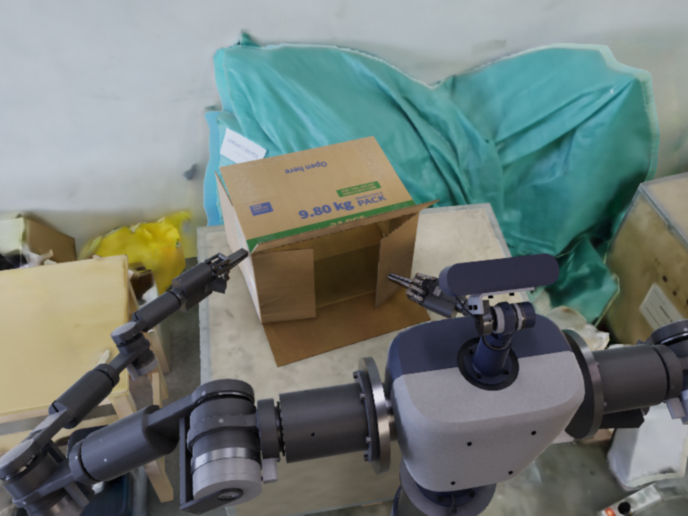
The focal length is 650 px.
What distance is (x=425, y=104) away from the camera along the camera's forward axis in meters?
2.178

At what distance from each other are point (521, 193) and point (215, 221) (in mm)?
1073

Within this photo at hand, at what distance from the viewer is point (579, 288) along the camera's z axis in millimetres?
2351

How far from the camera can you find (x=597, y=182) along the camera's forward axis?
87.63 inches

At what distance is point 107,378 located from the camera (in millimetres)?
1256

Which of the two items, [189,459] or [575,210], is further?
[575,210]

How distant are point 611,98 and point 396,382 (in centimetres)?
149.3

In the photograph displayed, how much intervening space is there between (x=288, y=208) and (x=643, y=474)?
1.528 metres

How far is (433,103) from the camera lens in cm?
218.0

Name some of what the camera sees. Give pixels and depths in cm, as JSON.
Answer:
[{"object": "brown cardboard box", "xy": [337, 279], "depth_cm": 186.4}]

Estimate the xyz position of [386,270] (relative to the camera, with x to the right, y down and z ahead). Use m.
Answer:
(0.112, 0.032, 1.705)

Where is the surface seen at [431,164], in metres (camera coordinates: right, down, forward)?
(0.294, -0.316, 2.176)

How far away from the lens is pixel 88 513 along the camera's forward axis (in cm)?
187.6

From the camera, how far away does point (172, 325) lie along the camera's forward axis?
2.631 meters

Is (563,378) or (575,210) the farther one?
(575,210)

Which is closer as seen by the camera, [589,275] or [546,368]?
[546,368]

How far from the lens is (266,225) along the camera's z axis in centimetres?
160.0

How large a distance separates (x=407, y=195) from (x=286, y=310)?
43.8 centimetres
